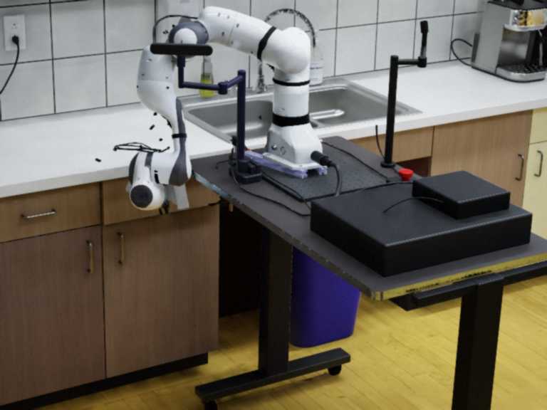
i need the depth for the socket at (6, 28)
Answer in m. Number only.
4.04
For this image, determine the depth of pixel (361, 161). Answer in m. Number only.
3.75
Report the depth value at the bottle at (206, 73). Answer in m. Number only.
4.45
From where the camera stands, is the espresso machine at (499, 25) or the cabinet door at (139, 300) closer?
cabinet door
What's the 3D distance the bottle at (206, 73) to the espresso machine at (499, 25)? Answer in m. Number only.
1.26
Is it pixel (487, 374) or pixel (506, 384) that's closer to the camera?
pixel (487, 374)
